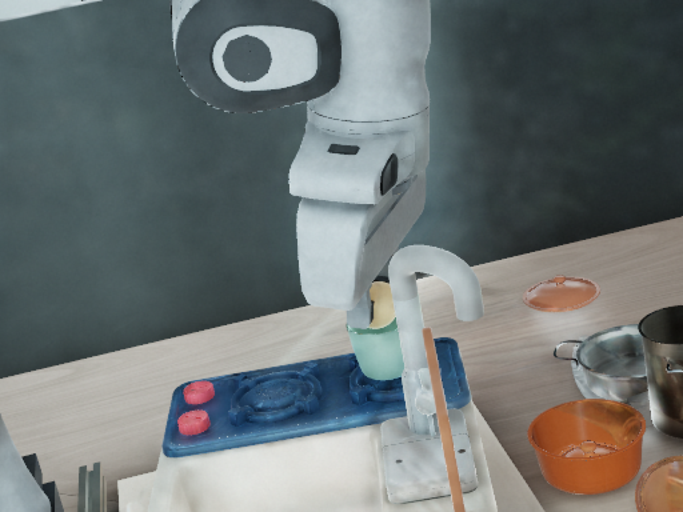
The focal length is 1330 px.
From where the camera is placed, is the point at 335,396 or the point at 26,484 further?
the point at 335,396

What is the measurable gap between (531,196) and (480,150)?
0.08 m

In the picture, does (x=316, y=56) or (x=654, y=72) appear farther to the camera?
(x=654, y=72)

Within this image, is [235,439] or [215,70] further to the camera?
[235,439]

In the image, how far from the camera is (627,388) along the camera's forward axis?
115.4 cm

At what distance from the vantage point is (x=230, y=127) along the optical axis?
55.64 inches

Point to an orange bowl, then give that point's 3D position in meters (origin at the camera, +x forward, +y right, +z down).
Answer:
[590,416], at (1.107, 0.207, 0.134)

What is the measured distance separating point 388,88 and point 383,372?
0.23 meters

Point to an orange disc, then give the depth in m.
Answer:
(564, 294), 1.372 m

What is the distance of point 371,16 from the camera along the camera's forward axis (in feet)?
2.91

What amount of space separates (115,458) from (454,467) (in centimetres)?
62.9

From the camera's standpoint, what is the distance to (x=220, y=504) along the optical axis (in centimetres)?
100.8

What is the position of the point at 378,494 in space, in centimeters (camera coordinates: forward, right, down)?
(99.8, 2.8, 17.9)

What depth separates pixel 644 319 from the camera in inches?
43.61

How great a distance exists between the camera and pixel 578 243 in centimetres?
151.9

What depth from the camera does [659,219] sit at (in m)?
1.53

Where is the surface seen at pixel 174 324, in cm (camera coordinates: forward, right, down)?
(147.9, -18.6, 7.6)

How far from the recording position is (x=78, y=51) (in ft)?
4.46

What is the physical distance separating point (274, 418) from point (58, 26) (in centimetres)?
54.2
